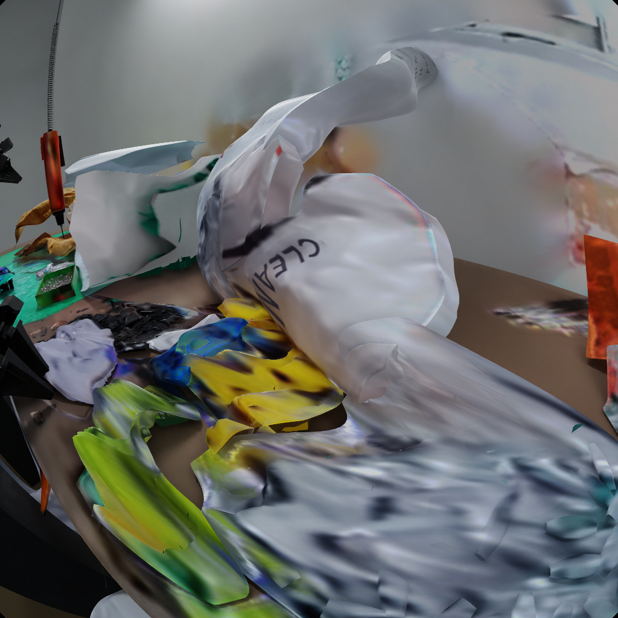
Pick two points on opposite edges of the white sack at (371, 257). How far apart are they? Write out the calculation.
Physical size ~ 18.7 cm
Opposite edges: (292, 343), (418, 206)
Size in pixels = sqrt((418 - 292)**2 + (343 - 206)**2) = 186 px
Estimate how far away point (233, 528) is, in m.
0.140
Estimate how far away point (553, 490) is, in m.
0.147
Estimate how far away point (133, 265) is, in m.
0.455
